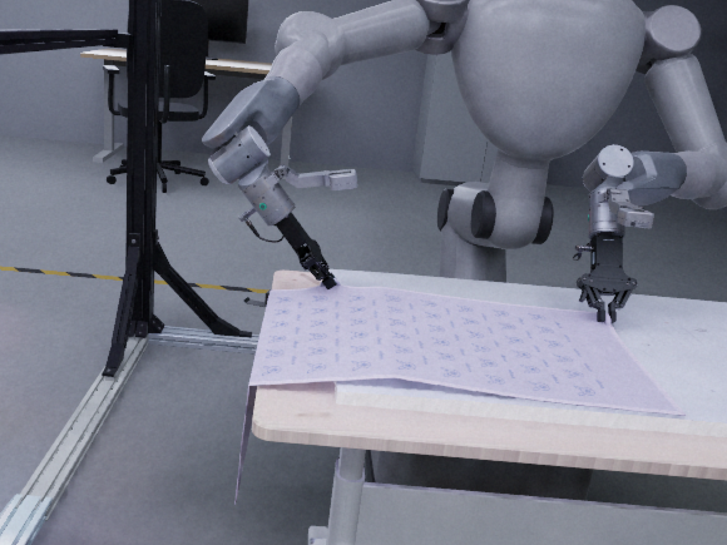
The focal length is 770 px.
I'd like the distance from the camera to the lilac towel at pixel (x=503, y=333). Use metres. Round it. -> 1.2
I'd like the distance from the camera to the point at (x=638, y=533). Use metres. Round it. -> 1.2
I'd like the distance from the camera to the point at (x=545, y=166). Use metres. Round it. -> 1.6
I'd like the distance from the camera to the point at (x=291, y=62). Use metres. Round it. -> 1.3
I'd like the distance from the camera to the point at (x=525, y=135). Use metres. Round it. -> 1.5
